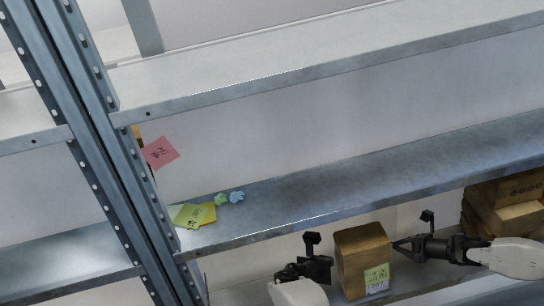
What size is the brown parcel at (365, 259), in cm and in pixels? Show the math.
Physical size ≈ 16.2 cm
Opposite edges: (336, 267), (390, 254)
Size in the image = √((390 - 336)² + (267 - 254)²) = 56 px
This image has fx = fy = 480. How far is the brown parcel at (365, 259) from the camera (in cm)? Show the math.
Distance = focal length · physical size / size in the image = 480 · 16.2 / 56 = 138.9 cm
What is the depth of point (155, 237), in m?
1.072
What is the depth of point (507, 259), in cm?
117.8
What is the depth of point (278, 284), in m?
1.113
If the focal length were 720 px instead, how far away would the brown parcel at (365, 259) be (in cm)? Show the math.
Distance = focal length · physical size / size in the image = 720 · 16.2 / 56 = 208.3 cm
